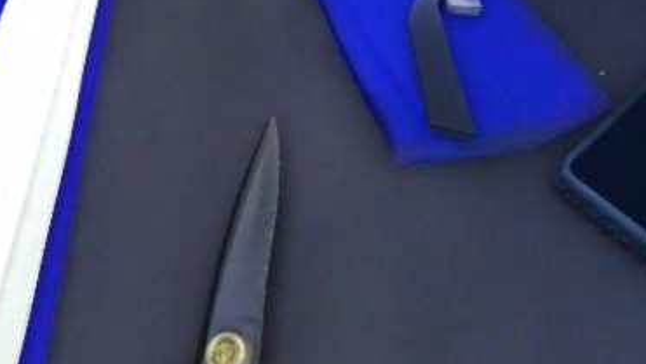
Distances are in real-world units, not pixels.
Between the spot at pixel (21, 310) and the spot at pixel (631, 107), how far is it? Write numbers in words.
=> Thirty-one centimetres
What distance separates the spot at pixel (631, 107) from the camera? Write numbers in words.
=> Twenty centimetres
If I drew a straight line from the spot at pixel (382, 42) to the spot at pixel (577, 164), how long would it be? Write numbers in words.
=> Twelve centimetres
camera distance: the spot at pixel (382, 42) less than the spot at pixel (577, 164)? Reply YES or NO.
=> NO
